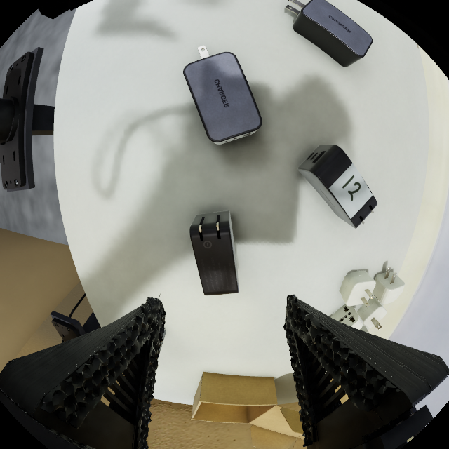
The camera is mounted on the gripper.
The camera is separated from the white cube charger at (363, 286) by 6.9 inches.
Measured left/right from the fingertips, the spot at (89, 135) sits 5.3 inches left.
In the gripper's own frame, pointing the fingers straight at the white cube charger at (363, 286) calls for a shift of 6.2 inches right and 2.1 inches down.
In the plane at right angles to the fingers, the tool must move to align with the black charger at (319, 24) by 3.0 inches right and 7.6 inches up.
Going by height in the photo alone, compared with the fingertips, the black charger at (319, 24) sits higher.
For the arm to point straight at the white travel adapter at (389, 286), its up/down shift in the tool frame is 2.3 inches down.
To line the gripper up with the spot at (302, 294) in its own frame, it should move 3.6 inches right and 3.0 inches down.
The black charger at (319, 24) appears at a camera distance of 3.3 inches.
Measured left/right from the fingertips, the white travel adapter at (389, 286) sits 7.9 inches right.
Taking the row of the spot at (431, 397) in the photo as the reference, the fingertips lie above it.
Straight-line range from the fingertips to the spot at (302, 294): 6.0 inches.
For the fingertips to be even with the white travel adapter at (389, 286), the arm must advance 2.4 inches.
